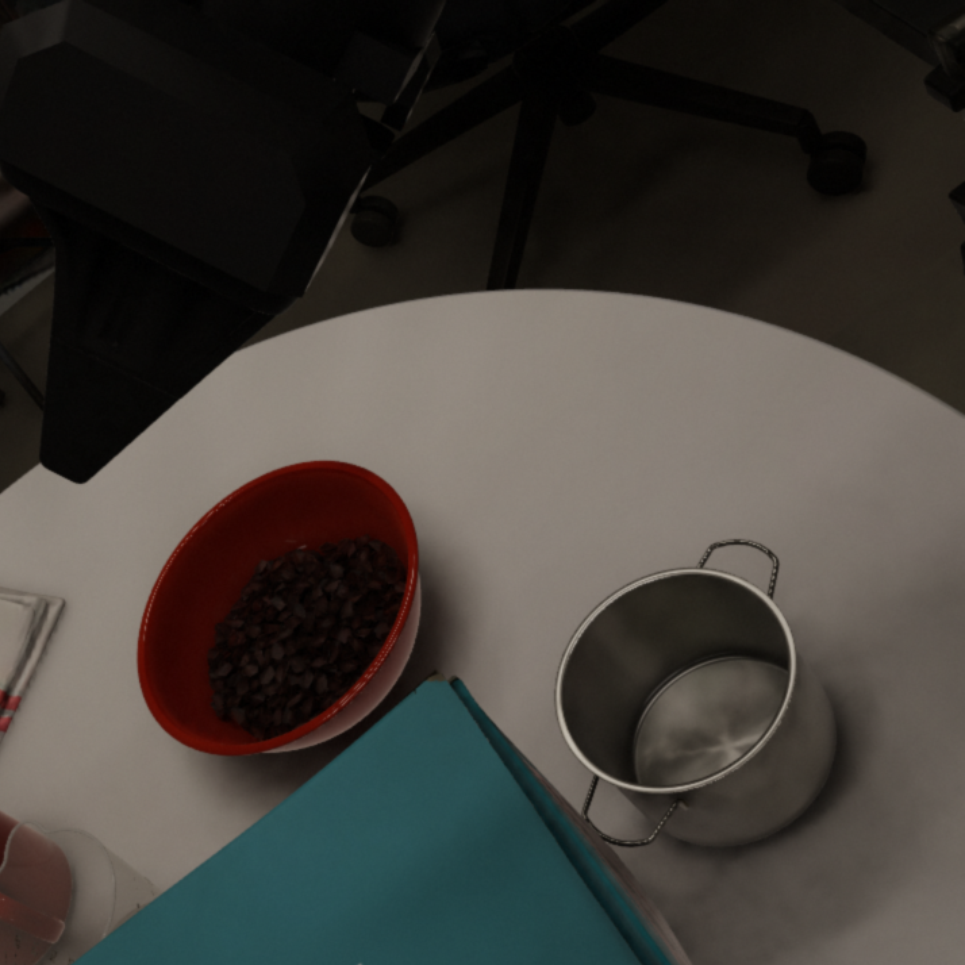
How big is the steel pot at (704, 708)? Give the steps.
Physical span ≈ 11.0 cm
Opposite edges: (640, 578), (736, 844)
Span in the image = sqrt((736 - 640)^2 + (844 - 578)^2) = 283 px
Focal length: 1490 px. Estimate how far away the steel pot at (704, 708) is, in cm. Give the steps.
Distance from the camera = focal length * physical span / span in the image = 1490 * 11.0 / 283 = 57.9 cm
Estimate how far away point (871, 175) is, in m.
1.69
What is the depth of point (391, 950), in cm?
45.9
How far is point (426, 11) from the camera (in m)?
0.30
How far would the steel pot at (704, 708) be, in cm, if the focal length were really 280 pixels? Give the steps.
Distance from the camera = focal length * physical span / span in the image = 280 * 11.0 / 283 = 10.9 cm
